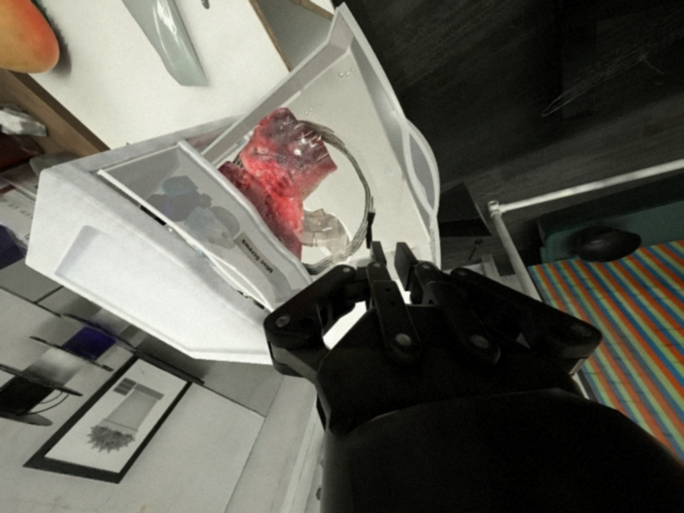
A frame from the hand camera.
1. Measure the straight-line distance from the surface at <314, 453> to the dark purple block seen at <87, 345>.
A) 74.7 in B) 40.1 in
B)
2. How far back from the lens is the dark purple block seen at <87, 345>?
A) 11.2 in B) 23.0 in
B)
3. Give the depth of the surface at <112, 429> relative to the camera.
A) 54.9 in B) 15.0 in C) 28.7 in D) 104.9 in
C)
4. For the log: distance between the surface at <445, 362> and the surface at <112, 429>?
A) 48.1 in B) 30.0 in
A)
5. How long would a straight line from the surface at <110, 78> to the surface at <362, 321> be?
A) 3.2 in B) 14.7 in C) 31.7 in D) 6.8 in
B)
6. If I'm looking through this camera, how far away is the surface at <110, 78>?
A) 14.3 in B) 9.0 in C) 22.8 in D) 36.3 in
B)
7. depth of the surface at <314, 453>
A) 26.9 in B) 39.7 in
B)
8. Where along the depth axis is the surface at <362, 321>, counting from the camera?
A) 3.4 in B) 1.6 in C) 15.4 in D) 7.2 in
A)
